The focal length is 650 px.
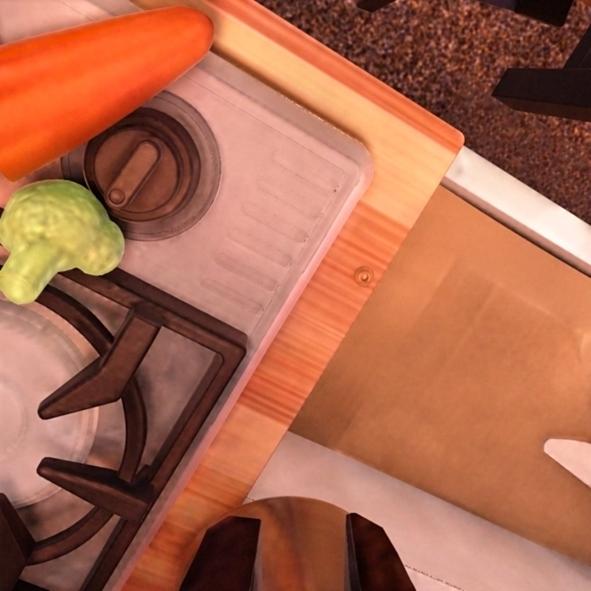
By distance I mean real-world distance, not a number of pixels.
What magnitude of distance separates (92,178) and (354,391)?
190 mm

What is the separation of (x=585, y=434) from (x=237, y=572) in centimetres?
28.3

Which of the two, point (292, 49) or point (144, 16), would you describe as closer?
point (144, 16)

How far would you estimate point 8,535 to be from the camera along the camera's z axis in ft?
0.721

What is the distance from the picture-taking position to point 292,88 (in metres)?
0.216

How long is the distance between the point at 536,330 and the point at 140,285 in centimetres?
21.9

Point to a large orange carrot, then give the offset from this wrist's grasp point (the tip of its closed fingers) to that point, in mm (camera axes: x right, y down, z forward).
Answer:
[47,88], offset (-64, -119, -4)

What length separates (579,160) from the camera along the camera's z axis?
781 millimetres

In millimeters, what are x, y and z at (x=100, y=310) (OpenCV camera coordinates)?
(-66, 5, 219)

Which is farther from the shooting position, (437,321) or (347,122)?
(437,321)

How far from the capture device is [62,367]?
218mm

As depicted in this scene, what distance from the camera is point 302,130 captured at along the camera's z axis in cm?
20.8

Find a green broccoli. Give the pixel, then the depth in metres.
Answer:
(90,242), 0.187 metres

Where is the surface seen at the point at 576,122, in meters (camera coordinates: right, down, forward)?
(0.329, -0.203, 0.767)

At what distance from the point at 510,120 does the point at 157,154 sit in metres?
0.663

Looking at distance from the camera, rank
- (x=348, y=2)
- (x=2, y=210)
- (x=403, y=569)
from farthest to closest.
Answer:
(x=348, y=2)
(x=2, y=210)
(x=403, y=569)

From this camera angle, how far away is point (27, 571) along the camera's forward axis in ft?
0.810

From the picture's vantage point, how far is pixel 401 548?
29.2 cm

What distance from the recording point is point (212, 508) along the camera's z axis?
0.856ft
